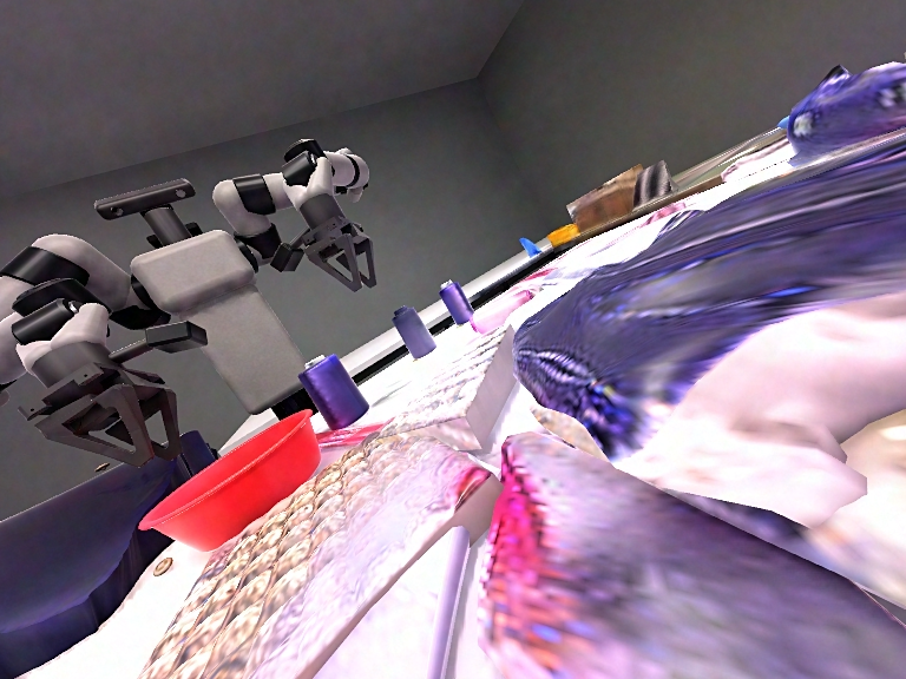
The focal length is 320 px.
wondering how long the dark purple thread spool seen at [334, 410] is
9.5 centimeters
